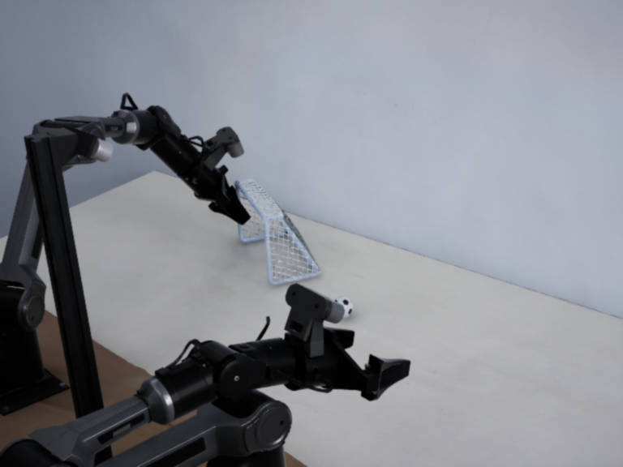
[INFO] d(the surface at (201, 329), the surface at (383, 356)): 0.3 metres
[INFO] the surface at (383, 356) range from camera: 2.3 metres
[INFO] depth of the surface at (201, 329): 2.5 metres
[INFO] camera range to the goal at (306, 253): 2.6 metres
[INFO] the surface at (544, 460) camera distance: 2.0 metres
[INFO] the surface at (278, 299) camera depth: 2.5 metres
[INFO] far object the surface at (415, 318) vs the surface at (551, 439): The surface at (415, 318)
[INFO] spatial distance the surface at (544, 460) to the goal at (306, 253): 0.7 metres
